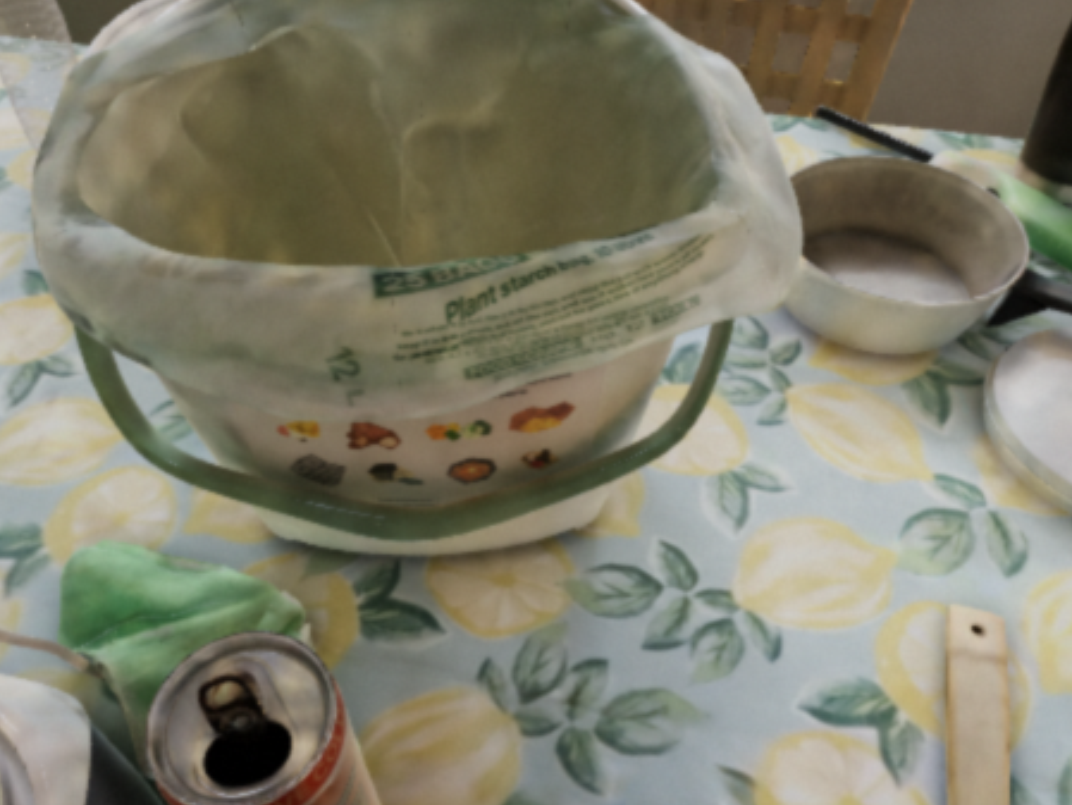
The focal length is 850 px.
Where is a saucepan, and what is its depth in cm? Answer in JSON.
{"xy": [898, 295], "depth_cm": 59.6}
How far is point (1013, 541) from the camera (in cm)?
46.8
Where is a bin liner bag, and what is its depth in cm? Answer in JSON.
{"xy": [230, 189], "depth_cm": 42.6}
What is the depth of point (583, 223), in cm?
44.8
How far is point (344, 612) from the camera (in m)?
0.442
